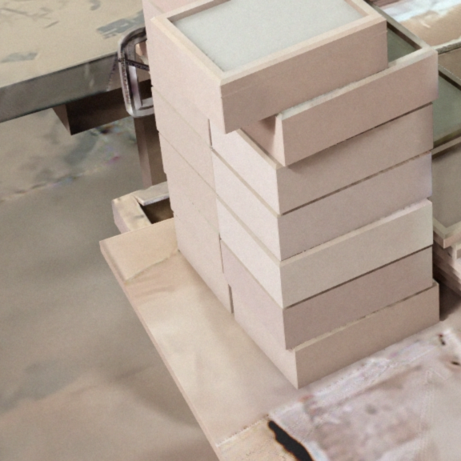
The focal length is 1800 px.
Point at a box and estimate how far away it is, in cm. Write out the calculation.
Position in the image: (302, 184)
Edge pixels: (233, 168), (423, 152)
Span in the image = √((423 - 233)² + (168 - 152)²) = 191 px
Actual span ≈ 18.5 cm
Distance = focal length × actual span / span in the image = 1800 × 18.5 / 191 = 174.3 cm
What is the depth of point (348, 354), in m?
1.860
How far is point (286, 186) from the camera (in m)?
1.687
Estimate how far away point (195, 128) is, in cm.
181.4
